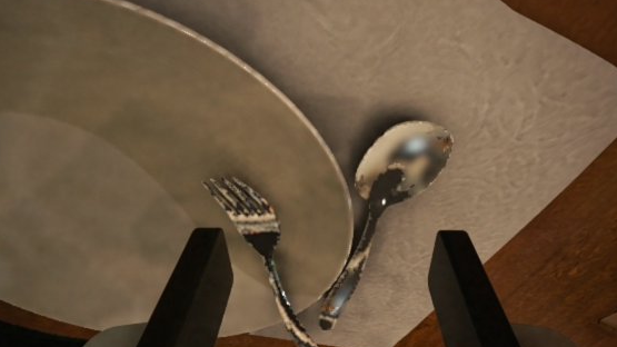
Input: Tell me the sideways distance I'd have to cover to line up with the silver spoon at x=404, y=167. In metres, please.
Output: Should be 0.036 metres to the right.
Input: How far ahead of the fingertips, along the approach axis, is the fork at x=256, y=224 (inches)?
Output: About 2.9 inches.
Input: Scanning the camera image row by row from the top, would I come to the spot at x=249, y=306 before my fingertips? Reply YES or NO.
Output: NO.
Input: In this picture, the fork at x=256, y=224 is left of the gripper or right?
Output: My answer: left.
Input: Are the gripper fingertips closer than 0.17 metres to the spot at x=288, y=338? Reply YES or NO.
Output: NO
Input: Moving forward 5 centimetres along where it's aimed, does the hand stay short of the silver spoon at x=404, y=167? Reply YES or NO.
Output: YES
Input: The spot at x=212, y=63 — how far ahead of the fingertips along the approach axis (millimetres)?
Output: Looks like 47 millimetres.
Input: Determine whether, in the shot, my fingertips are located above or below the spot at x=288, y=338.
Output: In the shot, the fingertips are above the spot at x=288, y=338.
